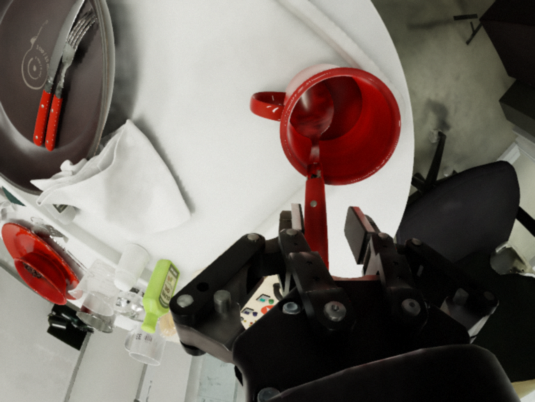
> Is the white cloth near 136,197 further left than the gripper is?
A) No
B) Yes
B)
> Is the surface at 230,105 further left than the gripper is?
A) No
B) Yes
B)
> Is the green bottle near 163,278 further left than the gripper is?
A) Yes
B) No
A)
